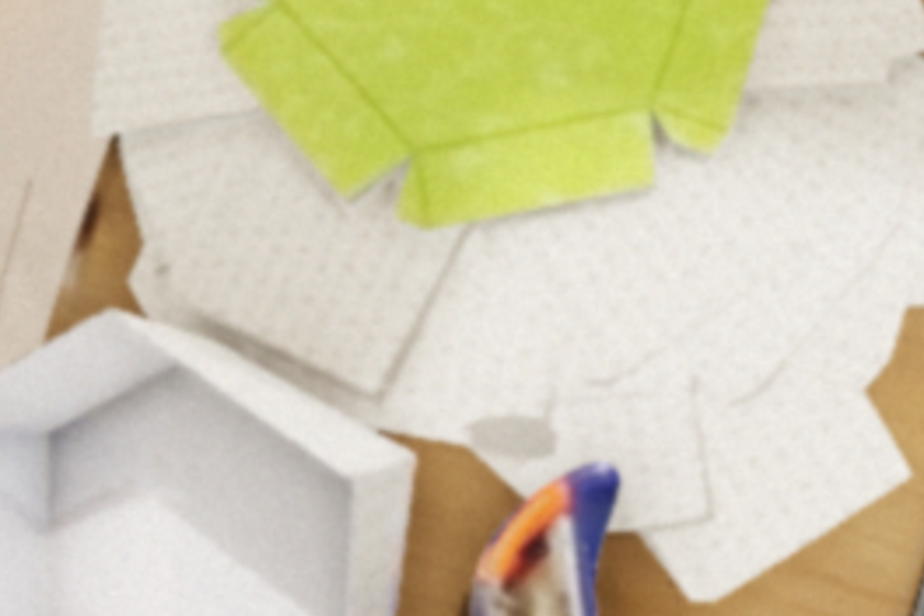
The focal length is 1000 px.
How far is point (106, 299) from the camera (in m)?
0.23
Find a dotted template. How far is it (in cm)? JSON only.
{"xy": [239, 183], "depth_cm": 22.1}
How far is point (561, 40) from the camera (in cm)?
21.4
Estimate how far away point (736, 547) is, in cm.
21.3
